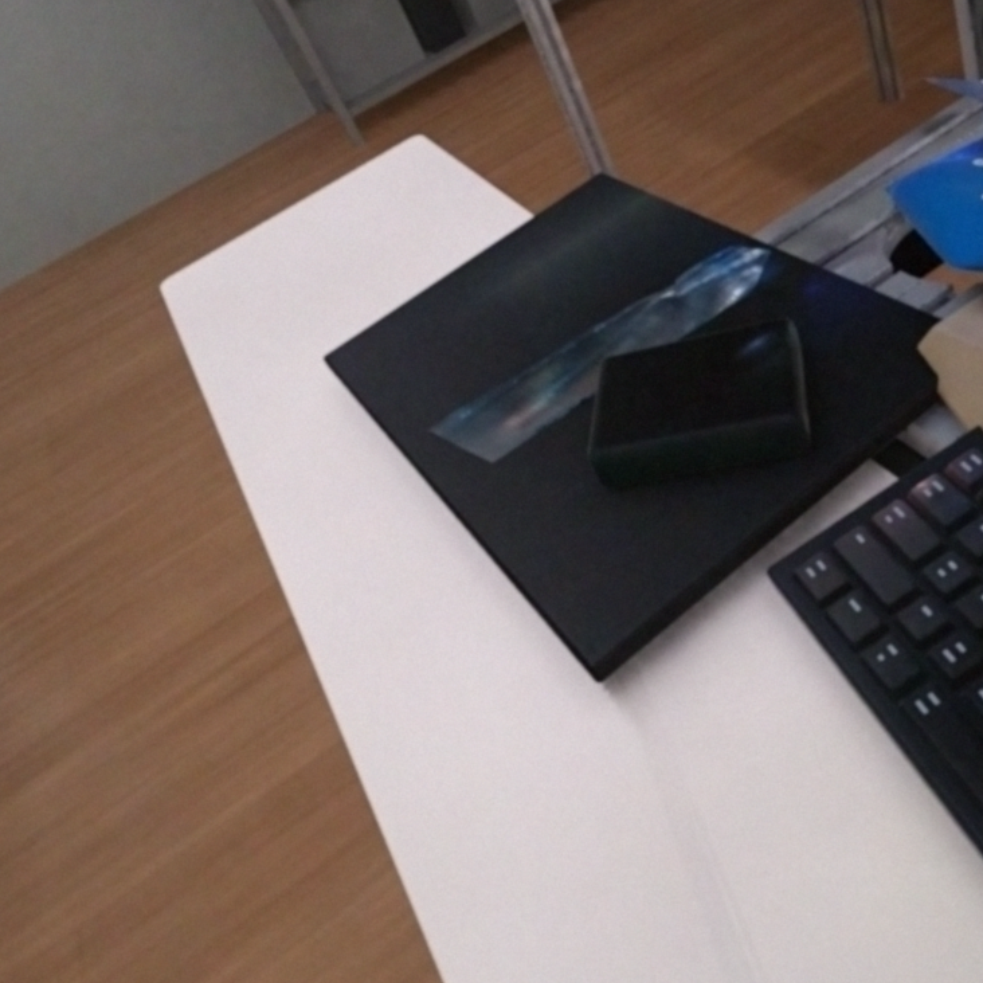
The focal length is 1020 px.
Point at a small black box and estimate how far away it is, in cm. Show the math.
Pixel: (690, 382)
Opposite edges: (592, 421), (804, 383)
Size in pixels = √((804 − 592)² + (421 − 383)²) = 215 px
Physical size ≈ 10.0 cm
Depth = focal length × physical size ÷ size in pixels = 1020 × 10.0 ÷ 215 = 47.4 cm
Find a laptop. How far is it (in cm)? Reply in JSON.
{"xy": [614, 566], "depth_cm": 44.0}
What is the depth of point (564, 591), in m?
0.439
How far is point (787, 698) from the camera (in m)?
0.397
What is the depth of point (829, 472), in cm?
44.0
